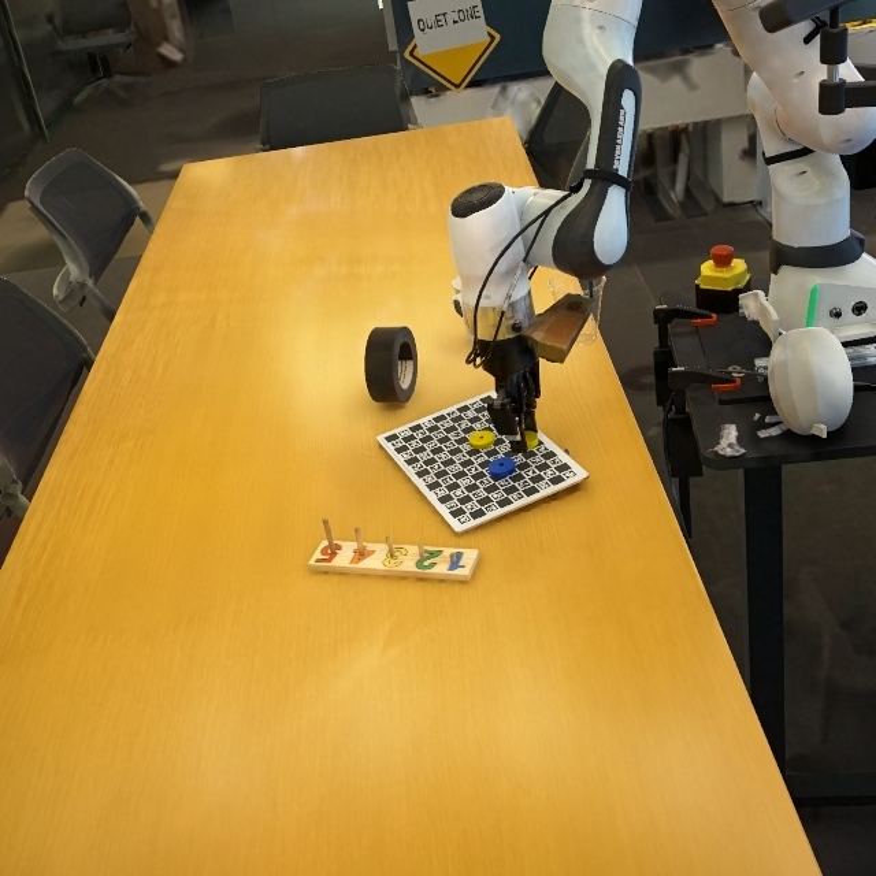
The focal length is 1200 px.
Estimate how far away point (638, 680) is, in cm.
129.4
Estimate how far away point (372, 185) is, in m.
2.933
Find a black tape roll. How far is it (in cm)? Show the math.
Location: (388, 349)
Opposite edges: (390, 325), (390, 403)
Size in the image = 403 - 325 = 78 px
Actual size: about 12.2 cm
Depth = focal length * actual size / size in the image = 1200 * 12.2 / 78 = 187.7 cm
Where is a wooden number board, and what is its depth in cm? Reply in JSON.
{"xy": [394, 565], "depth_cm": 151.9}
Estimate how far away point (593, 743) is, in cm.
122.3
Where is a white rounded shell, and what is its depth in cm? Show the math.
Location: (804, 375)
Opposite edges: (768, 370), (842, 346)
Size in the image = sqrt((842 - 768)^2 + (370 - 346)^2) = 78 px
Actual size: about 10.0 cm
Depth = focal length * actual size / size in the image = 1200 * 10.0 / 78 = 153.8 cm
